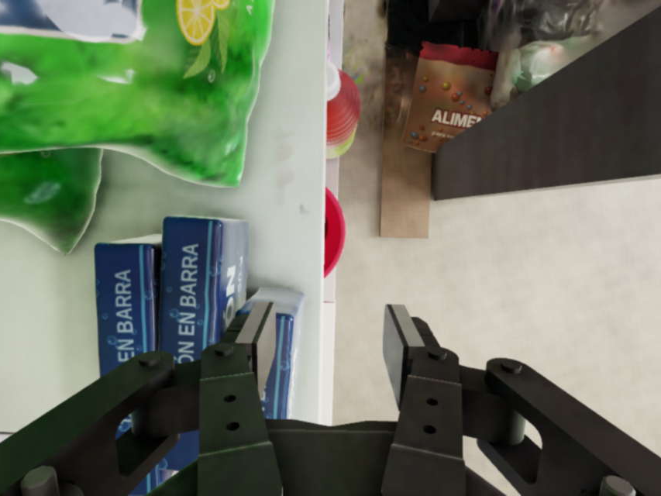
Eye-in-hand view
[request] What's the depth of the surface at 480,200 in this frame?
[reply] Close to 118.8 centimetres.
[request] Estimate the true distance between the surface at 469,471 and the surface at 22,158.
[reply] roughly 21.4 centimetres
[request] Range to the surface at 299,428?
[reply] About 8.8 centimetres from the camera.
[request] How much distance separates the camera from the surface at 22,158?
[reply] Approximately 18.7 centimetres.
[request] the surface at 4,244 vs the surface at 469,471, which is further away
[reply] The surface at 4,244 is further.
